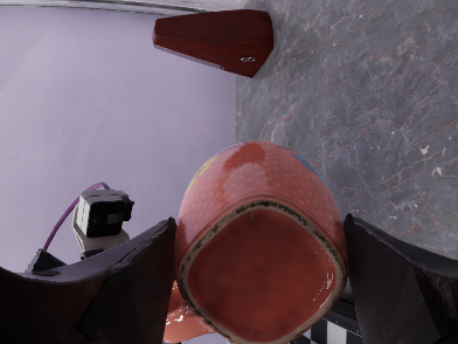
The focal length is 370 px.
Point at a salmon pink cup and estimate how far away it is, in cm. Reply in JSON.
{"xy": [264, 276], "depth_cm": 11.4}
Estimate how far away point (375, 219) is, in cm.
36.7
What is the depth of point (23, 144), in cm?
68.1
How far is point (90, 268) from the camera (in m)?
0.082
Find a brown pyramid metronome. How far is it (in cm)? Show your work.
Location: (237, 49)
Endpoints: (154, 43), (273, 43)
Span in the image = 273 - 154 = 119 px
Real span ≈ 20.2 cm
Depth = focal length · real span / span in the image = 370 · 20.2 / 119 = 62.8 cm
